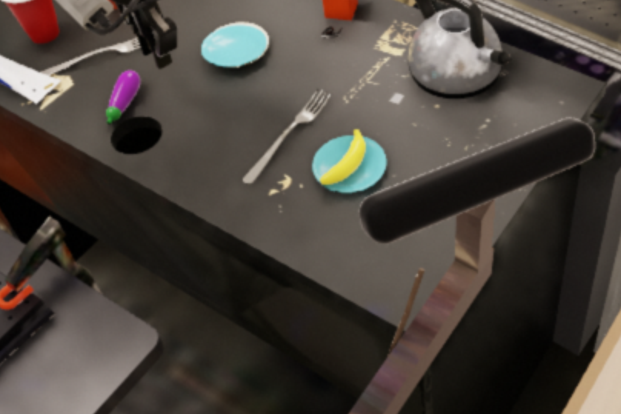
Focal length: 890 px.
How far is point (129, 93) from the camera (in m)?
1.293
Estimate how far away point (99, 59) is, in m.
1.376
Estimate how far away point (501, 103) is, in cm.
128.1
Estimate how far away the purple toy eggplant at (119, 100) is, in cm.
135.0
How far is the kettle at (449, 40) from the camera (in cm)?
127.9
